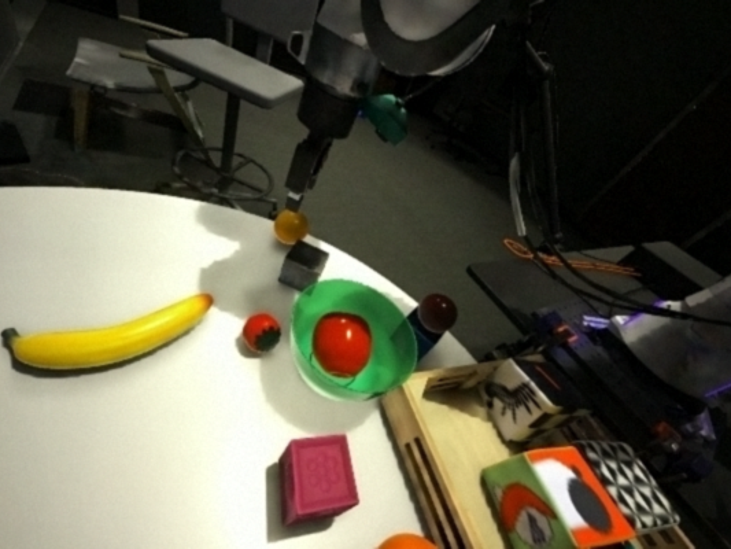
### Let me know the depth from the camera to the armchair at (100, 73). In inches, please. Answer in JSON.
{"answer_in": 57.0}

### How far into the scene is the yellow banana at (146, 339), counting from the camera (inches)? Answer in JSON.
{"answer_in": 11.3}

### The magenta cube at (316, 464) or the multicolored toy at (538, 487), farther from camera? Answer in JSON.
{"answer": "multicolored toy"}

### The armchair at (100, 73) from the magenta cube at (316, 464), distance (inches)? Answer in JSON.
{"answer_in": 84.9}

